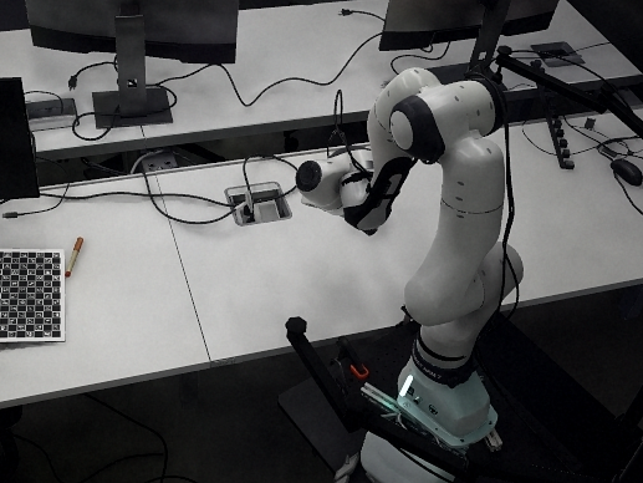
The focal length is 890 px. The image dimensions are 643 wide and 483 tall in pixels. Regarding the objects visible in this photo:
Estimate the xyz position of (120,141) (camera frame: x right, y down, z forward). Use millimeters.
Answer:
(-591, -294, 2600)

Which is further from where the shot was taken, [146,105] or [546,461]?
[146,105]

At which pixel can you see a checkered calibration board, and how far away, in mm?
[11,278], 2174 mm

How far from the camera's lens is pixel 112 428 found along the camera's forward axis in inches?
109.08

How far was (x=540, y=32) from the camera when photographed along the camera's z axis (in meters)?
3.284

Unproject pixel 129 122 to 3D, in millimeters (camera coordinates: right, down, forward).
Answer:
(-577, -358, 2667)

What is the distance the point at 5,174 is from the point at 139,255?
15.36 inches

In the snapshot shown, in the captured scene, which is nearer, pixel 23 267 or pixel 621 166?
pixel 23 267

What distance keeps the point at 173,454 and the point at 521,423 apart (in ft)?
3.958

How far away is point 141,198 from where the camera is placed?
2.452 m

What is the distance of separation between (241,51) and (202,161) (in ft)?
2.637

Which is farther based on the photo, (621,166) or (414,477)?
(621,166)

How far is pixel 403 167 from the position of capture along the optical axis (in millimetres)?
1750

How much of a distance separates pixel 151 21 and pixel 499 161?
4.459 ft

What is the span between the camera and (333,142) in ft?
12.779

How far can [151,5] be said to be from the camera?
2.482 m

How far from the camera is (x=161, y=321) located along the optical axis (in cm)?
215.3

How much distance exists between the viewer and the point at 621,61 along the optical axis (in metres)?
3.197
